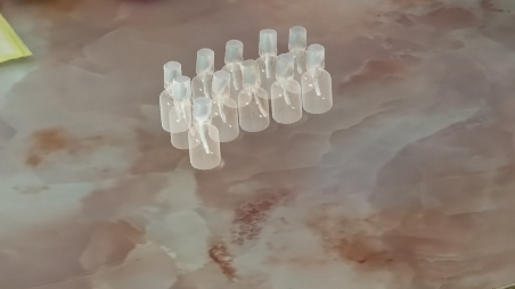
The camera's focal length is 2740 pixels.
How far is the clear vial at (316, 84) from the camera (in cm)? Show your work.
Physical size: about 5.0 cm
Opposite edges: (314, 44), (318, 113)
Apparent size = sqrt((318 - 314)^2 + (113 - 44)^2) = 69 px
Distance from the camera = focal length * physical size / apparent size = 2740 * 5.0 / 69 = 198.6 cm
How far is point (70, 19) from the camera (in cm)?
203.1
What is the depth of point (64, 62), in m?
1.979
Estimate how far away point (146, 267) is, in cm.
175.6
